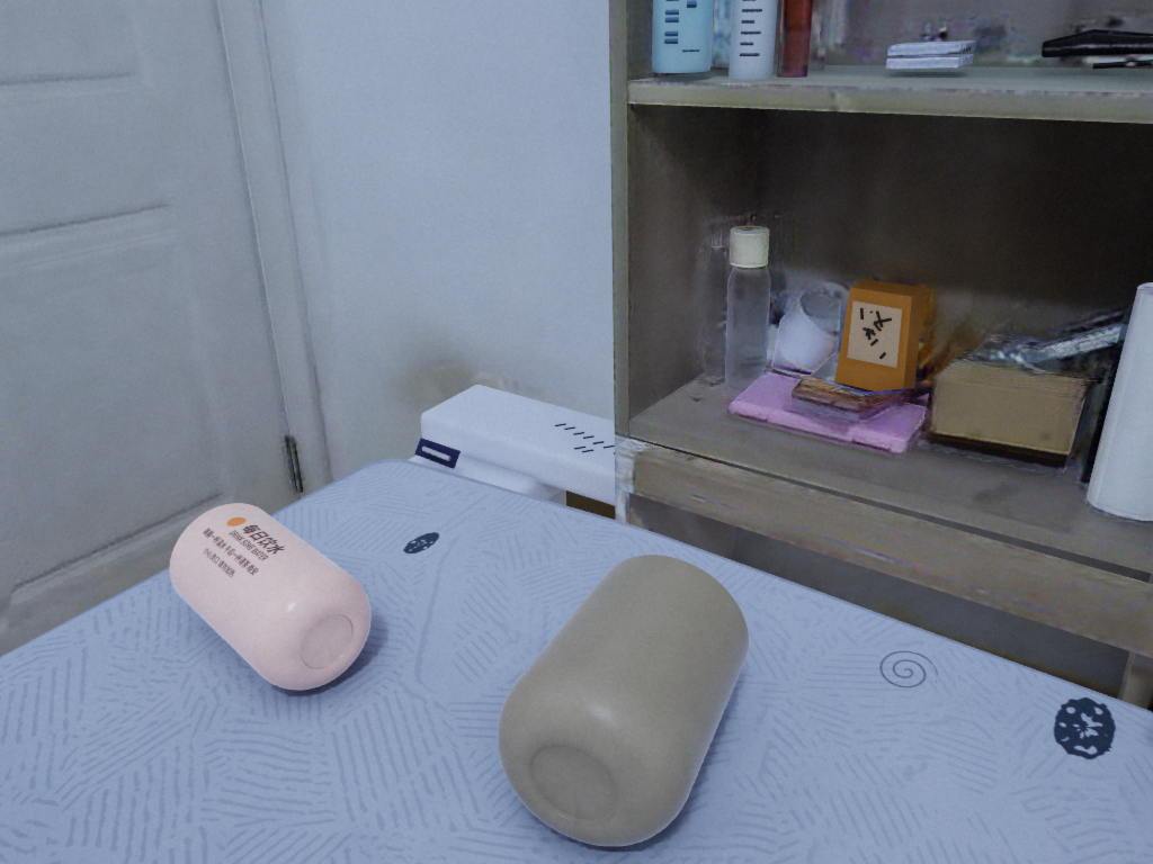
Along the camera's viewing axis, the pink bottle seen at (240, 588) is 17 inches out.
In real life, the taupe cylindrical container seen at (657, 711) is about 5 inches long.
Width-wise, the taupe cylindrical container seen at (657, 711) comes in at 3 inches.
